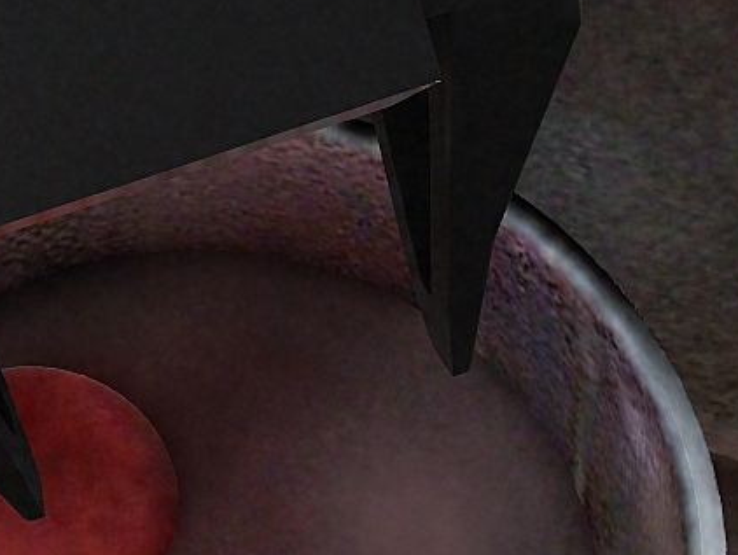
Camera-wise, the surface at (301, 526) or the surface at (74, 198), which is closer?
surface at (74, 198)
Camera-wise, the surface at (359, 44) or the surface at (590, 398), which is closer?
surface at (359, 44)
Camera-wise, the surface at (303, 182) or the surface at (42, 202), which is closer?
surface at (42, 202)
